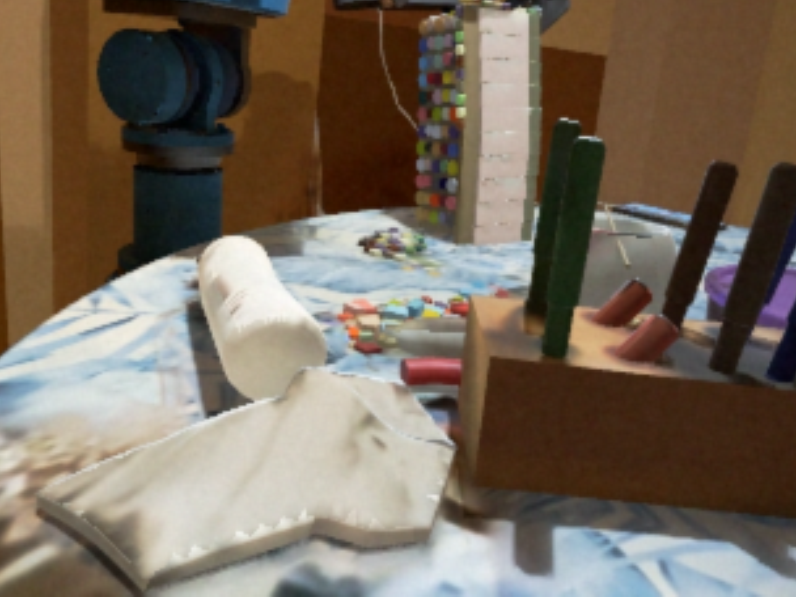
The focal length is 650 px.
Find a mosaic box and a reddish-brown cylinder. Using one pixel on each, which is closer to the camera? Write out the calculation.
Mosaic box: pixel (493, 108), depth ≈ 72.8 cm
Reddish-brown cylinder: pixel (627, 294), depth ≈ 34.8 cm
Depths: 34.8 < 72.8
Closer: reddish-brown cylinder
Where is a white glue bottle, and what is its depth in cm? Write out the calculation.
Position in the image: (265, 357)
Opposite edges: (214, 343), (287, 290)
Apparent size = √((287 − 214)² + (343 − 290)²) = 90 px
Actual size ≈ 5.1 cm
Depth = focal length × actual size / apparent size = 650 × 5.1 / 90 = 36.8 cm
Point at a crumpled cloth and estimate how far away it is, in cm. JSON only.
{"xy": [234, 506], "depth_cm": 26.4}
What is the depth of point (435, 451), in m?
0.32
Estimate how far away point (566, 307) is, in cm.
29.4
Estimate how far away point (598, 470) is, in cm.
30.6
